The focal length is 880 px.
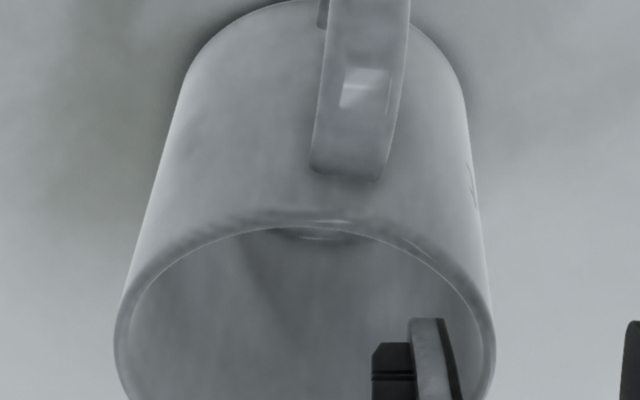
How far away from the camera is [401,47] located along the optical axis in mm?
158

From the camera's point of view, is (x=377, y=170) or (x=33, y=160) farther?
(x=33, y=160)

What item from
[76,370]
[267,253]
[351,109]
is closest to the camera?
[351,109]

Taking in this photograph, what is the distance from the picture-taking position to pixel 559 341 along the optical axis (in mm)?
309

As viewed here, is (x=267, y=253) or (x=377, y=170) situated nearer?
(x=377, y=170)

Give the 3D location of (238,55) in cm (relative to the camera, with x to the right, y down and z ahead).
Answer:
(-2.0, -3.5, 21.6)

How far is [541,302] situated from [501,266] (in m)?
0.022

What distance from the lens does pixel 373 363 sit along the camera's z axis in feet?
0.495

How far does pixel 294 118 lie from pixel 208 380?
7.3 centimetres

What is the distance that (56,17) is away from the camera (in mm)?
239

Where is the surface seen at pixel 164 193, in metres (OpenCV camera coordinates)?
(-0.033, -0.001, 0.187)

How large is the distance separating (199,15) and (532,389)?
7.28 inches

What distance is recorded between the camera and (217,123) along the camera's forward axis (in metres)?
0.194

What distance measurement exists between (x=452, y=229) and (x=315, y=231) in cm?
10.0

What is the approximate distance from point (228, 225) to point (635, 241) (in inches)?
6.65

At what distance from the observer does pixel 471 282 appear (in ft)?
0.559

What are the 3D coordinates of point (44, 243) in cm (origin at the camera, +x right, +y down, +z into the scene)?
(-9.0, 1.4, 28.6)

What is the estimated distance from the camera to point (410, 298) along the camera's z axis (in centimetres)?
24.2

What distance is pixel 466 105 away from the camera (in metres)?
0.253

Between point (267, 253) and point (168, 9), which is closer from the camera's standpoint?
point (168, 9)

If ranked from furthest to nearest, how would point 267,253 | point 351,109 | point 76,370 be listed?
point 76,370
point 267,253
point 351,109

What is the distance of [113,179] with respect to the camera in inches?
10.66

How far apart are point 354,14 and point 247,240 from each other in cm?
11.7
